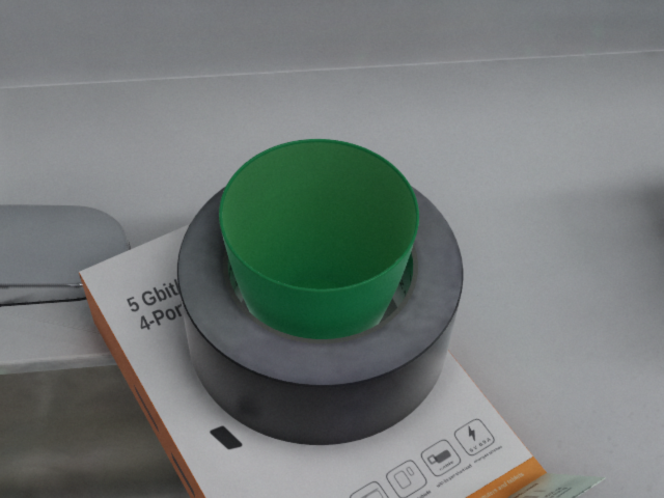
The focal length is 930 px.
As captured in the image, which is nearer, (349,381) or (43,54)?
(349,381)

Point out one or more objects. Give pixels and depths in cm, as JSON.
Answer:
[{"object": "green cup", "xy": [298, 205], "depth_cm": 40.5}]

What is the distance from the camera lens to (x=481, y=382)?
0.45 meters

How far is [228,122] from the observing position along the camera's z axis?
0.56 m

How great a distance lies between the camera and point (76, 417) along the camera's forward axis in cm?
51.2

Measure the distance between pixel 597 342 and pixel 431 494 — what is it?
0.477ft

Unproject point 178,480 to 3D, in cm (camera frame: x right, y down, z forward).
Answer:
(-9.4, 14.2, 56.8)

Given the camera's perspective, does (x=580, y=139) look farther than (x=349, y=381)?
Yes

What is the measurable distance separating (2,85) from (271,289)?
0.32m

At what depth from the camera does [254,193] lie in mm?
386

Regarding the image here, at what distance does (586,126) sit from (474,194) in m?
0.09

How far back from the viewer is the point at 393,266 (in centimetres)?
34.2

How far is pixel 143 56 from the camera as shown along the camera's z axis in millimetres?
567

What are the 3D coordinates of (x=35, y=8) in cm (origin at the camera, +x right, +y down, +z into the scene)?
(-17.0, -13.8, 53.1)

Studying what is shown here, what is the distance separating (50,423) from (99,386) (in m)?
0.05

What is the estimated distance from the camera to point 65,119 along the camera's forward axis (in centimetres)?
55.7

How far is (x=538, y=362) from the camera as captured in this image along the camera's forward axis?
46.1 cm

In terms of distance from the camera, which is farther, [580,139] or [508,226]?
[580,139]
